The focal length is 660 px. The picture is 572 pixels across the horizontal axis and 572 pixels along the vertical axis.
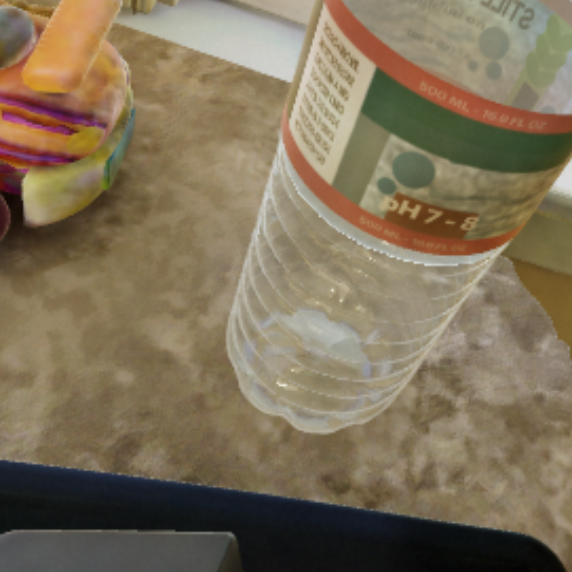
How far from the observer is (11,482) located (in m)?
0.135

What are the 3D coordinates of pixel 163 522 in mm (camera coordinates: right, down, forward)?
(-24, 48, 139)

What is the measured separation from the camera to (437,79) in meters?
0.107

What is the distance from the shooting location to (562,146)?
0.388 ft

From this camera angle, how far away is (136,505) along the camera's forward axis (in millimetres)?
137

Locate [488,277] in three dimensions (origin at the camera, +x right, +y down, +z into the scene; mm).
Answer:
(89, -4, 275)

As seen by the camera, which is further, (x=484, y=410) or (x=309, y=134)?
(x=484, y=410)

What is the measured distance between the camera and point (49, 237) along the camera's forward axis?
0.780 ft

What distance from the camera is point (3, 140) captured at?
8.22 inches

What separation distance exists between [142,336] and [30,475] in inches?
3.44

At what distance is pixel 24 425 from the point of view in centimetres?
19.6

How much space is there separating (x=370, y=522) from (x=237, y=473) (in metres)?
0.064

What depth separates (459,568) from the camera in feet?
0.484

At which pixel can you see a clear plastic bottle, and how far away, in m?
[452,62], 0.104 m

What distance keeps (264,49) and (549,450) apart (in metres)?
0.307

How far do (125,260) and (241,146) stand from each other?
82mm
